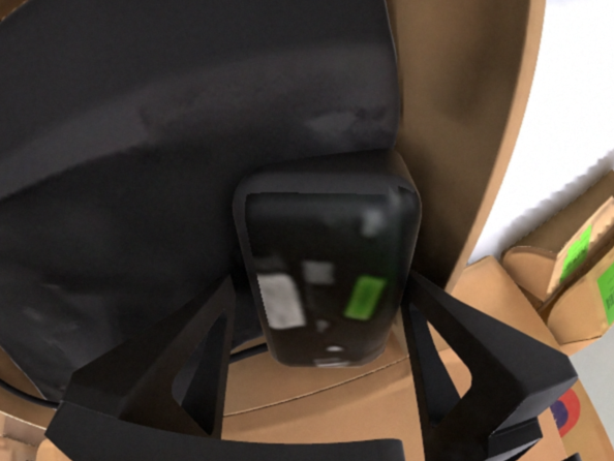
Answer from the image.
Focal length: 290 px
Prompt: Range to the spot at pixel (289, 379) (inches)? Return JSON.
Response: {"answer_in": 6.0}

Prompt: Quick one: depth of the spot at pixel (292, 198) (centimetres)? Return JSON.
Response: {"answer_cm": 8.0}

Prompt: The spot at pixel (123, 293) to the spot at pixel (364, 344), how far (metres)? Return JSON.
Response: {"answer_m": 0.107}

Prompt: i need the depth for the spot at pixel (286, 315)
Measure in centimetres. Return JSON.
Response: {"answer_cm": 10.9}

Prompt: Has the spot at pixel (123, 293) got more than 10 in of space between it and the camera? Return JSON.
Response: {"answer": false}

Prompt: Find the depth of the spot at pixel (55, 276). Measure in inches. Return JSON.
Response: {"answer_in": 3.3}

